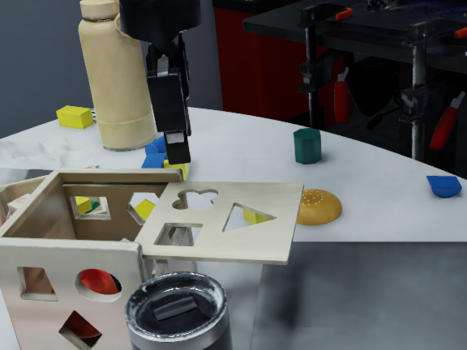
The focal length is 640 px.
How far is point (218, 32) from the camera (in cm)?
247.6
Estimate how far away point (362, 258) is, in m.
0.659
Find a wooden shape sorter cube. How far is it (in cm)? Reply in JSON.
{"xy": [20, 249], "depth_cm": 53.6}
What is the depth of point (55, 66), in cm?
217.4
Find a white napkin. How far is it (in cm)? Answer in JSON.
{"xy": [6, 162], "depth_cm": 87.0}
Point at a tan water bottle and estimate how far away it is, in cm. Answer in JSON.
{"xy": [112, 87], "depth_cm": 97.2}
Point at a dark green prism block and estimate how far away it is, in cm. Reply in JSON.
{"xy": [306, 136], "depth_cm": 89.1}
